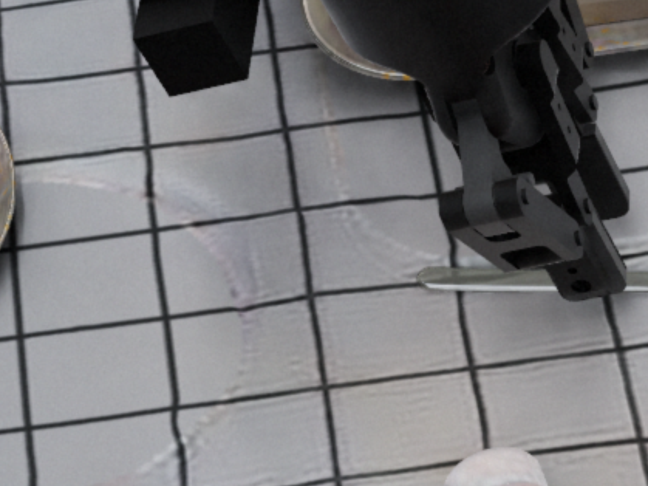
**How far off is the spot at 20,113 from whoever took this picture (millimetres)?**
~1103 mm

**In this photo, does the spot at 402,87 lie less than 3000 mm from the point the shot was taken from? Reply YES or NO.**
YES

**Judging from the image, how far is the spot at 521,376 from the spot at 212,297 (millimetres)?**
~106 mm

